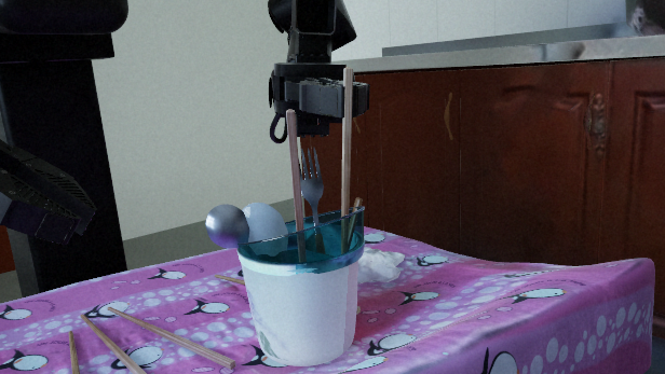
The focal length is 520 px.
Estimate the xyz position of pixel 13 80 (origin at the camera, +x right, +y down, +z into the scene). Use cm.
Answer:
(-49.3, -16.5, 80.4)

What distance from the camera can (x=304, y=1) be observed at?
0.62 metres

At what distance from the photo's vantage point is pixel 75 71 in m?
0.86

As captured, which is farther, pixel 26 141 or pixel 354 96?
pixel 26 141

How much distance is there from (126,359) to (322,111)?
1.034ft

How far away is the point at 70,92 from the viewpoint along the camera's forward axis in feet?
2.83

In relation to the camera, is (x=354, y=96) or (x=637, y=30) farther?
(x=637, y=30)

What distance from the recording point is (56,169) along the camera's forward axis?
45.9cm

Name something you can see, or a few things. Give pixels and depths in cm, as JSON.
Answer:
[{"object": "white utensil holder", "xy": [295, 278], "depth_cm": 46.0}, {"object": "fork", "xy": [311, 185], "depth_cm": 56.5}, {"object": "wooden chopstick", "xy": [345, 138], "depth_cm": 46.6}, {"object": "steel spoon", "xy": [222, 219], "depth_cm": 48.7}]

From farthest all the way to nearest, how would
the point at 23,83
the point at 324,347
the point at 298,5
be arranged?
1. the point at 23,83
2. the point at 298,5
3. the point at 324,347

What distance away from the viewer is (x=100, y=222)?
0.92 metres

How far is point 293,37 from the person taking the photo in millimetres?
887

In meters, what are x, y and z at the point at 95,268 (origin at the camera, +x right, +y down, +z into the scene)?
(-0.421, 0.146, 0.924)

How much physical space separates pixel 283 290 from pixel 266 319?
0.04 metres

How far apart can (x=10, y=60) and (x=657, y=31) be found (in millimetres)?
1419

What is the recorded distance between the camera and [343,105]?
1.502ft

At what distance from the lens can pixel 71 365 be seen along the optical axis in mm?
519

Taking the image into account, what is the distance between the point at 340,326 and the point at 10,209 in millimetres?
293
